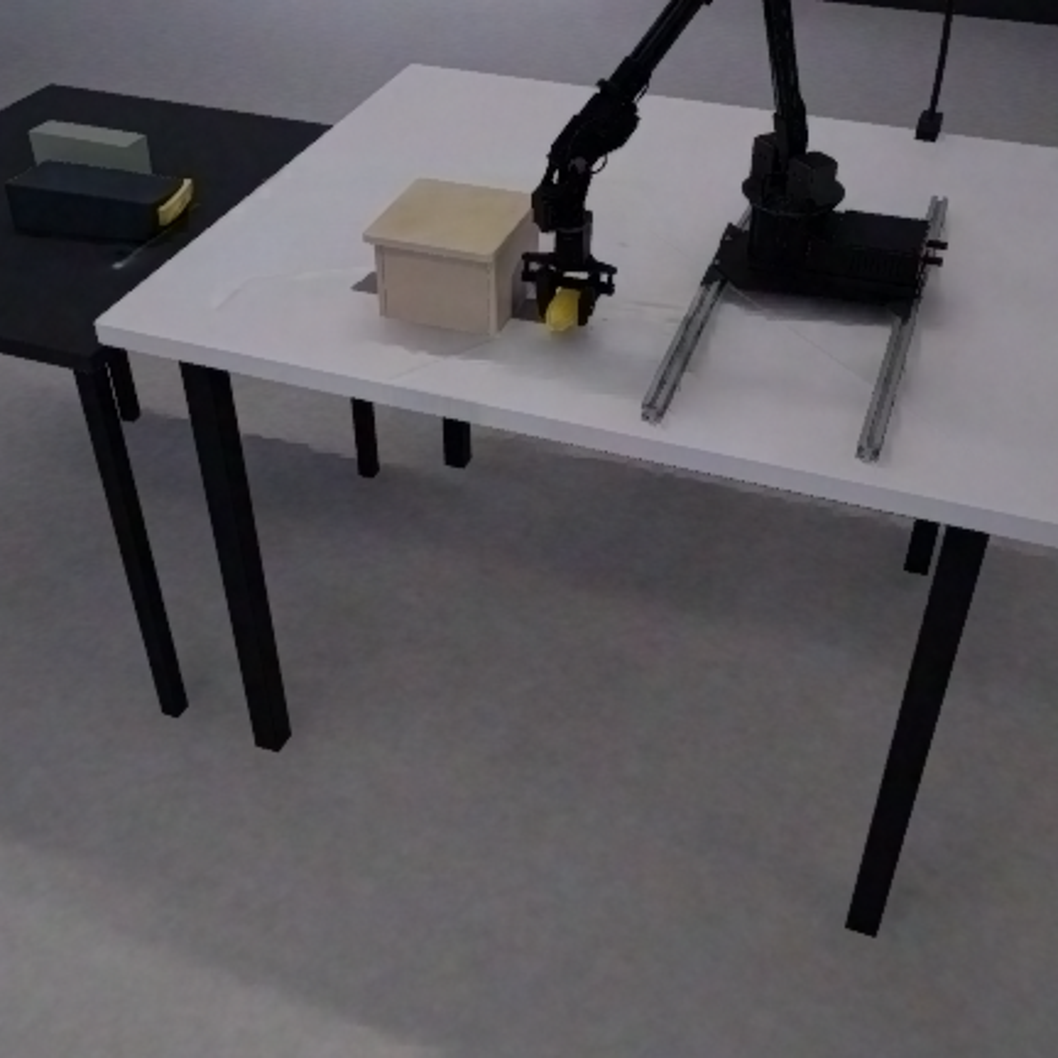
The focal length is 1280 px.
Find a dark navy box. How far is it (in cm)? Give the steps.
Position in the image: (60, 192)
Endpoints: (5, 190), (188, 211)
Apparent size = sqrt((188 - 5)^2 + (211 - 190)^2) = 184 px
True size: about 24.2 cm
Depth = focal length * true size / apparent size = 1280 * 24.2 / 184 = 168.3 cm
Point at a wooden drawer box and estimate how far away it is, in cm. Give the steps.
Position in the image: (434, 277)
Endpoints: (362, 240), (516, 265)
Apparent size = sqrt((516 - 362)^2 + (265 - 240)^2) = 156 px
True size: about 16.6 cm
Depth = focal length * true size / apparent size = 1280 * 16.6 / 156 = 136.2 cm
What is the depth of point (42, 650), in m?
2.046
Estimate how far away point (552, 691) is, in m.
1.969
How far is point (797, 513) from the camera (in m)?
2.316
